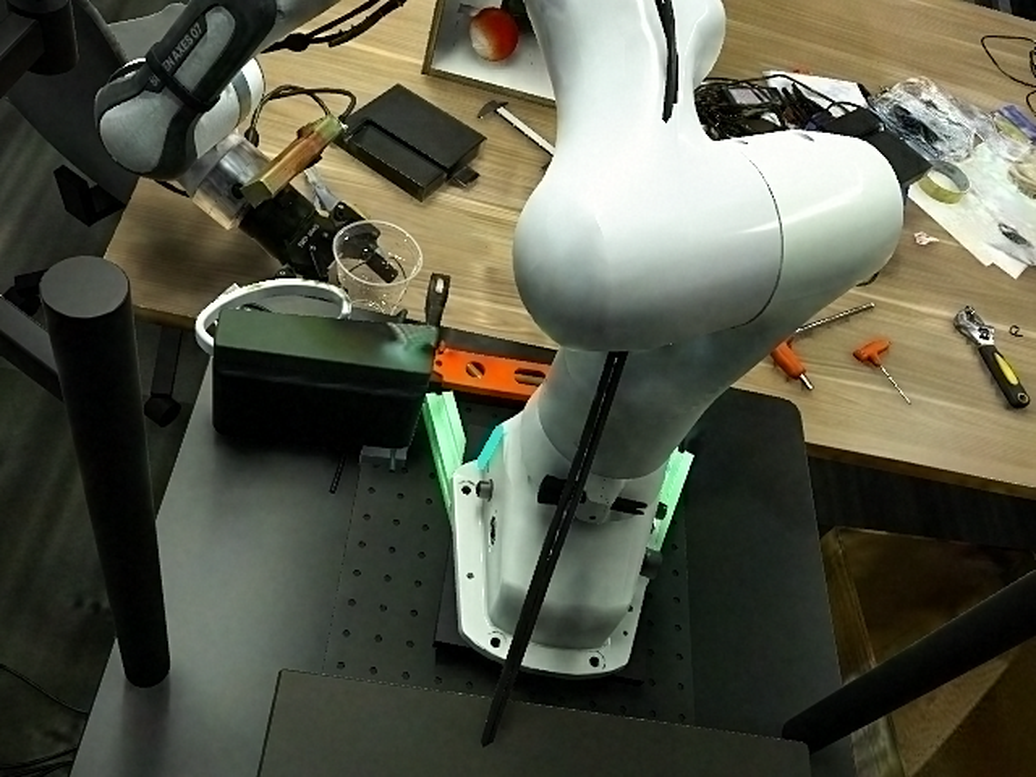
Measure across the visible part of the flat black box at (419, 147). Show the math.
Real size ≈ 17.9 cm
Edges: (361, 108), (470, 181)
Size in pixels = √((470 - 361)² + (181 - 108)²) = 131 px
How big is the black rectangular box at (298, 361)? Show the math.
Real size ≈ 18.3 cm
Edges: (204, 351), (430, 376)
Size in pixels = √((430 - 204)² + (376 - 351)²) = 227 px
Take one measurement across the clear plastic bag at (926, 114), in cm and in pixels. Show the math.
Real size ≈ 17.5 cm
Edges: (892, 88), (972, 148)
Size in pixels = √((972 - 892)² + (148 - 88)²) = 100 px
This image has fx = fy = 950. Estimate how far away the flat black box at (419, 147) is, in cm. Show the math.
Depth = focal length × real size / size in pixels = 950 × 17.9 / 131 = 129.8 cm
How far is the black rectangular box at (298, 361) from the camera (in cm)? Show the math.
Depth = focal length × real size / size in pixels = 950 × 18.3 / 227 = 76.6 cm
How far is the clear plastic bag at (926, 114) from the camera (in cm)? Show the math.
Depth = focal length × real size / size in pixels = 950 × 17.5 / 100 = 166.2 cm
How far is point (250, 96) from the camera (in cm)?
94.2
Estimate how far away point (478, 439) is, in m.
0.839
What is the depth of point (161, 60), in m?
0.808
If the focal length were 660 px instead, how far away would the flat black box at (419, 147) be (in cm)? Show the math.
Depth = focal length × real size / size in pixels = 660 × 17.9 / 131 = 90.2 cm
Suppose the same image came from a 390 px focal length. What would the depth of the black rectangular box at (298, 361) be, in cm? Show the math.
Depth = focal length × real size / size in pixels = 390 × 18.3 / 227 = 31.4 cm
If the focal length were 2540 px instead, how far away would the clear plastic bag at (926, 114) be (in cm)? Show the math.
Depth = focal length × real size / size in pixels = 2540 × 17.5 / 100 = 444.5 cm
